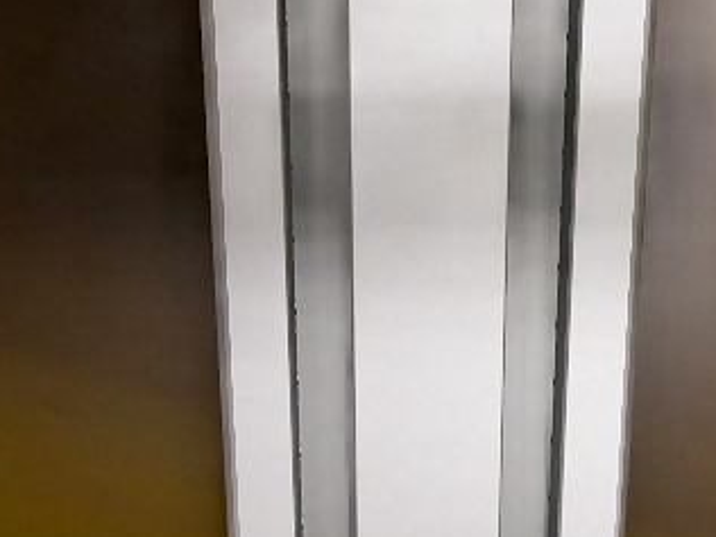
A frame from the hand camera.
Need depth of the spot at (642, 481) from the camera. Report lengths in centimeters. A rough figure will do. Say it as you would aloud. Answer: nineteen centimetres
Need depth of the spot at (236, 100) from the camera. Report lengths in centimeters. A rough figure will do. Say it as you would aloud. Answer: fifteen centimetres
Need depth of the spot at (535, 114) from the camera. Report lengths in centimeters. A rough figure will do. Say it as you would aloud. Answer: sixteen centimetres
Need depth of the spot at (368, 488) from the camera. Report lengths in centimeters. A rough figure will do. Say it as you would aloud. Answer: sixteen centimetres
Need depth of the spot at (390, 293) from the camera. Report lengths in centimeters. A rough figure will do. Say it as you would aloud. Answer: sixteen centimetres
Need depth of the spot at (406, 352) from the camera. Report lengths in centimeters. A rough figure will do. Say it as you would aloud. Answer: sixteen centimetres
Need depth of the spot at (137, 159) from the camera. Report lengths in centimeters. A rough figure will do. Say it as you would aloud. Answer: eighteen centimetres
